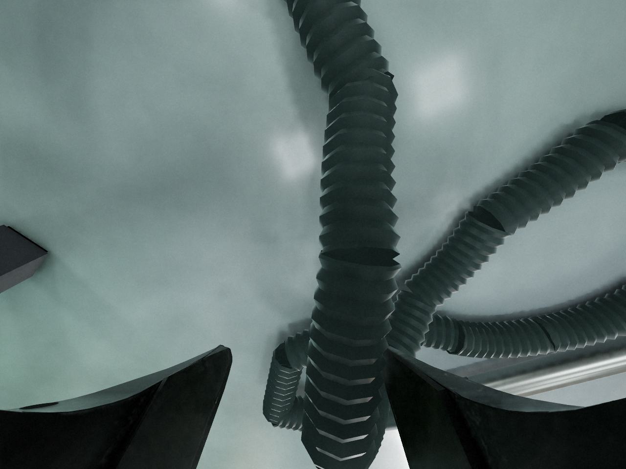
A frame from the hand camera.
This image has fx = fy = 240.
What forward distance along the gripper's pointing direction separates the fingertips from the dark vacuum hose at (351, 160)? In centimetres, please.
2.5 centimetres
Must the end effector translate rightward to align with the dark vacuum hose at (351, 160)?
yes
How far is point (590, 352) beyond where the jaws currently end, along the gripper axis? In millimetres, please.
86 millimetres
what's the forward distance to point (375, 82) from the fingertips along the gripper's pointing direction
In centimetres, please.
5.4 centimetres
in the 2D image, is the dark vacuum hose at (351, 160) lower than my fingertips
no
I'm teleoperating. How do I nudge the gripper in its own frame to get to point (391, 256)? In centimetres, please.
4.1 centimetres to the right, 4.5 centimetres up and 1.2 centimetres forward
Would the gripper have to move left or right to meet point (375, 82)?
right
